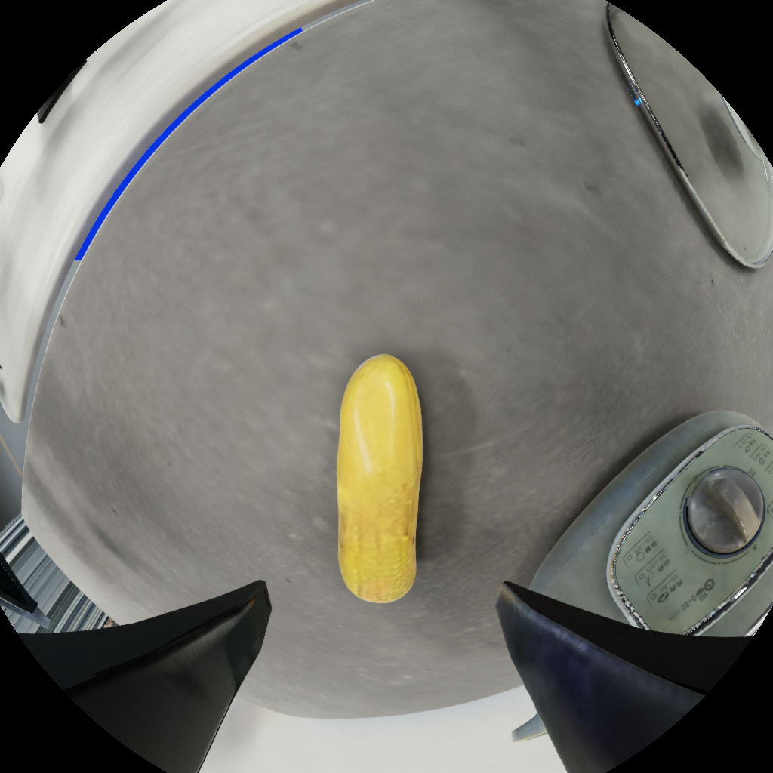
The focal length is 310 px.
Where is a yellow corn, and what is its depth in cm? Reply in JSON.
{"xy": [366, 540], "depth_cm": 11.6}
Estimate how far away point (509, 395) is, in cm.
13.5
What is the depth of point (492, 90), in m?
0.087
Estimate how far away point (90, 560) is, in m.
0.210
